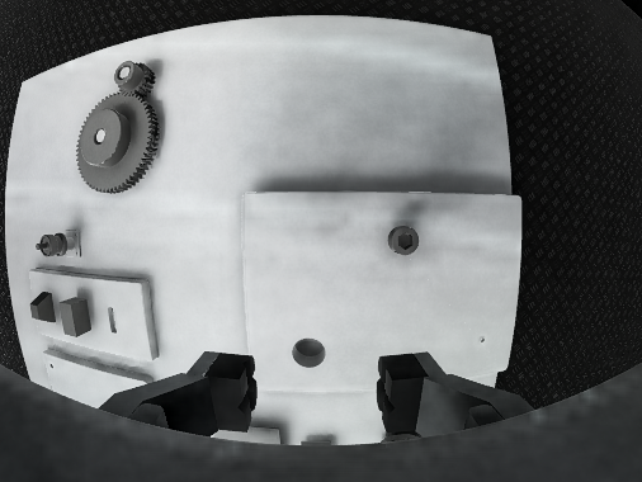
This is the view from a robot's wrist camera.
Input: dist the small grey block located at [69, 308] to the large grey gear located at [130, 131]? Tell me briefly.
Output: Around 0.11 m.
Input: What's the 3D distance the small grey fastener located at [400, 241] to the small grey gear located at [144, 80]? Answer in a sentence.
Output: I'd say 0.17 m.
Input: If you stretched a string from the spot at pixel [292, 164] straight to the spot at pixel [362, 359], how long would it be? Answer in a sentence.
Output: My estimate is 0.11 m.
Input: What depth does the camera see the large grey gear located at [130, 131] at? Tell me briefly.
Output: 0.14 m or so.
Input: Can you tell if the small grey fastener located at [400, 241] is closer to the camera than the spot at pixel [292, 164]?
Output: Yes.
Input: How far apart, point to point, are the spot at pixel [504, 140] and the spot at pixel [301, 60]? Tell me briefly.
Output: Somewhere around 0.13 m.
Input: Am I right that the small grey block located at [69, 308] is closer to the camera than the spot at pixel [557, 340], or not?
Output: Yes.
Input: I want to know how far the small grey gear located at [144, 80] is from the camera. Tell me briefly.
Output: About 0.14 m.
